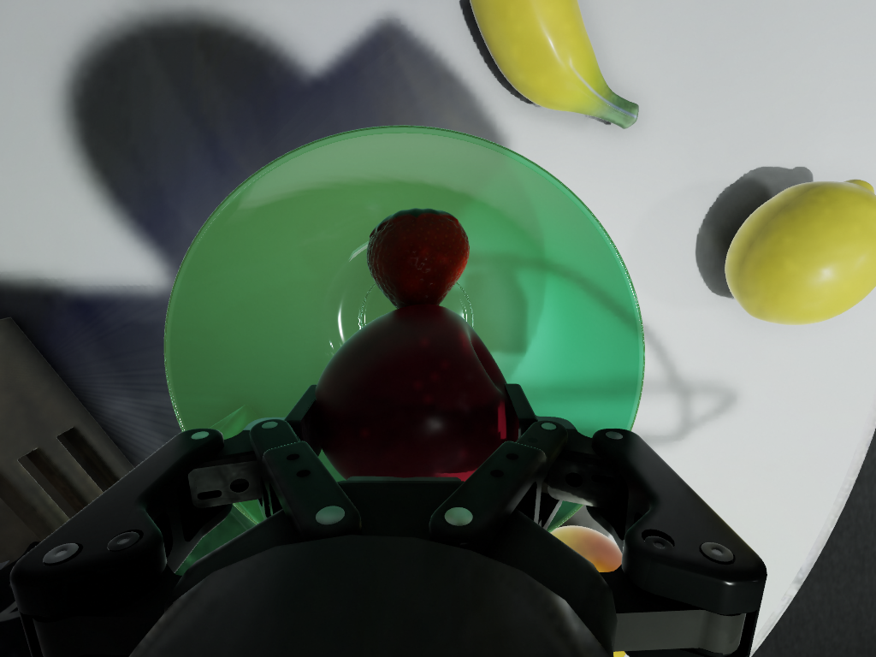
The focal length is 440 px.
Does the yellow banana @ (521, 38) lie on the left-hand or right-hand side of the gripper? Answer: Right for the yellow banana @ (521, 38).
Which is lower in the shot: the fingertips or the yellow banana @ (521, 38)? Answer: The fingertips are lower in the shot.
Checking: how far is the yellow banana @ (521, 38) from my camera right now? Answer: It's roughly 16.1 centimetres from the lens.
